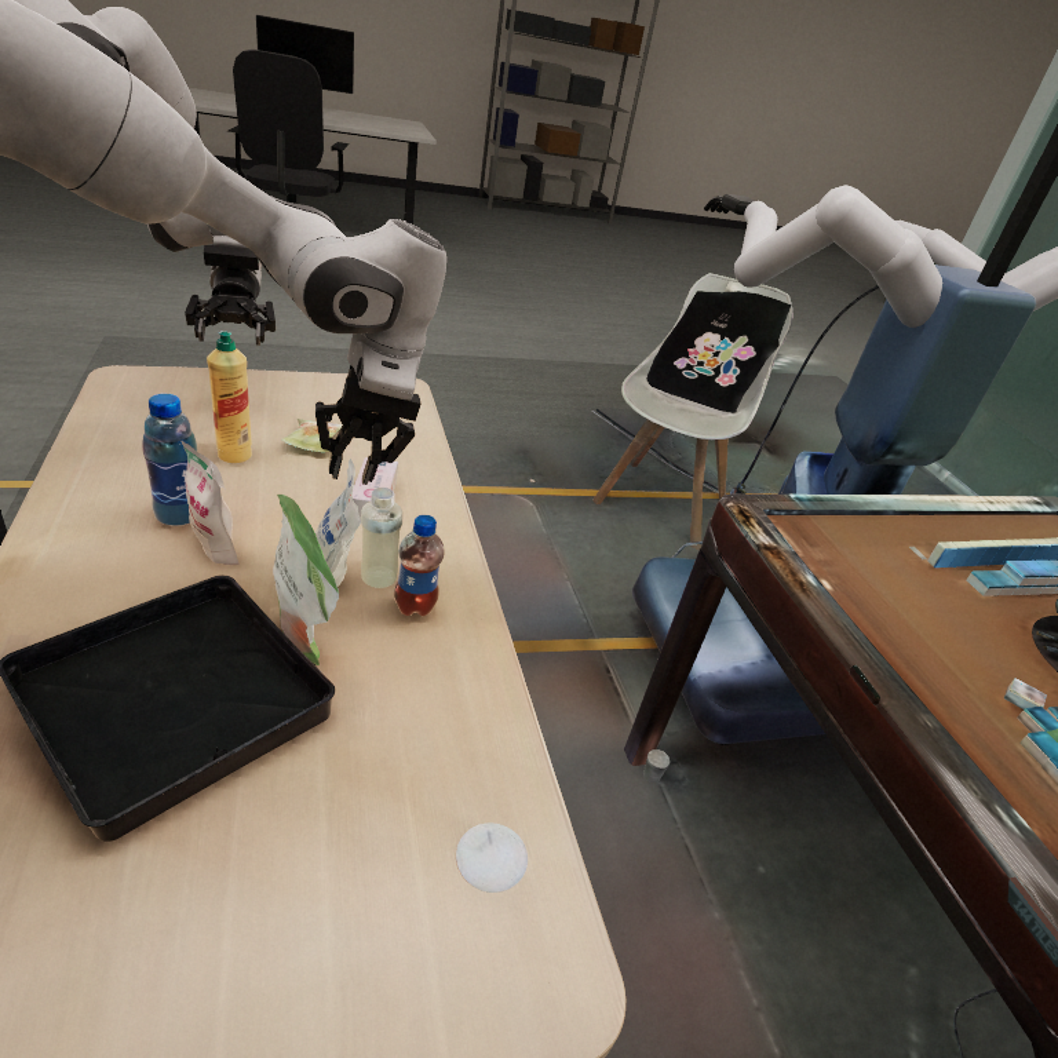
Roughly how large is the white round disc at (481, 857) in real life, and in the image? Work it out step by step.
Actual size ≈ 7.6 cm
Endpoints: (456, 857), (527, 857)
Size in the image = 527 − 456 = 71 px
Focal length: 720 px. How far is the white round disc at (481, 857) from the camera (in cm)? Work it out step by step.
Depth = focal length × actual size ÷ size in the image = 720 × 7.6 ÷ 71 = 77.1 cm
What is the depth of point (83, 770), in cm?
75.7
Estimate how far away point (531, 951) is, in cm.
68.7
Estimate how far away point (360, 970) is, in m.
0.650
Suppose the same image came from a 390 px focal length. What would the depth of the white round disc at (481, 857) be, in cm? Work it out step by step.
Depth = focal length × actual size ÷ size in the image = 390 × 7.6 ÷ 71 = 41.7 cm
